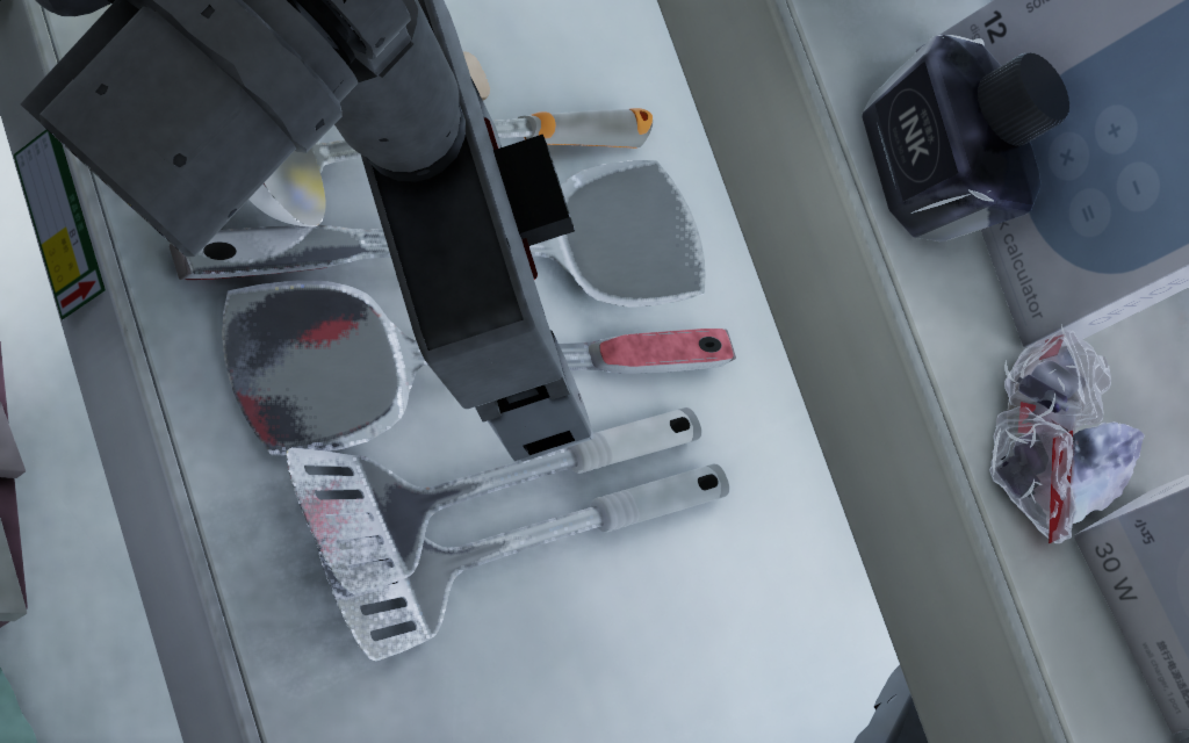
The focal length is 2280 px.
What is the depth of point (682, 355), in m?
1.33
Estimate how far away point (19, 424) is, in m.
1.61
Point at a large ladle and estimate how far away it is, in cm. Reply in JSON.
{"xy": [607, 122], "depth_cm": 135.6}
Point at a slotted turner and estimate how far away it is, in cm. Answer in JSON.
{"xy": [396, 500], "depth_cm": 115.4}
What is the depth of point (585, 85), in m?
1.40
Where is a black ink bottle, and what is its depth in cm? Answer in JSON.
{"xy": [910, 118], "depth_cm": 79.0}
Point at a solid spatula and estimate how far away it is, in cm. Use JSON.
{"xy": [308, 367], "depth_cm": 114.0}
